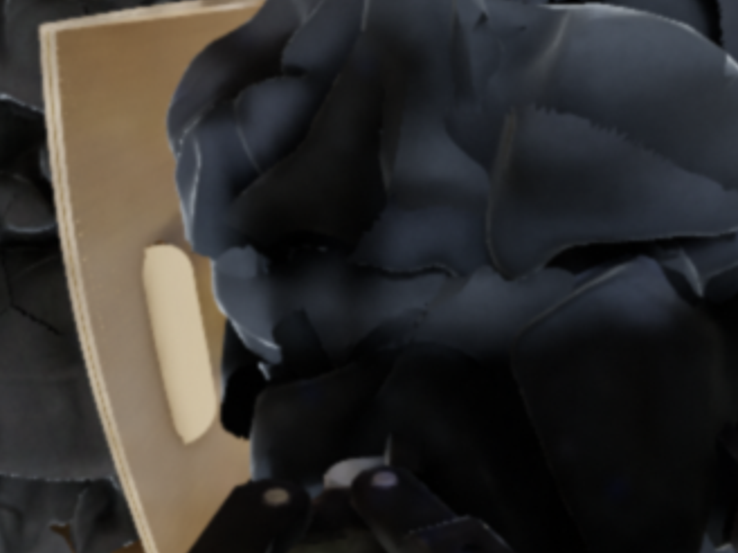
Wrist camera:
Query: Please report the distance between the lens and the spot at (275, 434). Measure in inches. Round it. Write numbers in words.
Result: six inches
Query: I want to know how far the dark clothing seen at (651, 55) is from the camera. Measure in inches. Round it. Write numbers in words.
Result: four inches
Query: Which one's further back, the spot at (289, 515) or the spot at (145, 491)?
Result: the spot at (145, 491)
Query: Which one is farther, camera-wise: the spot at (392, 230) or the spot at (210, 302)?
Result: the spot at (210, 302)
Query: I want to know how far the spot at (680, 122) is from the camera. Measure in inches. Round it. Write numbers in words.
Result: four inches
